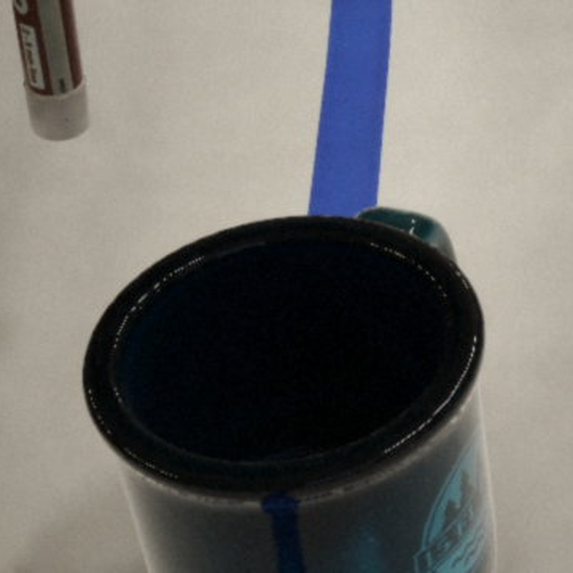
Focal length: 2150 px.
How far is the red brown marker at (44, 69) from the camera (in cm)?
61.9
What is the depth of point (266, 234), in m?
0.583
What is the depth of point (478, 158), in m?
0.754
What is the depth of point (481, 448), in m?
0.564
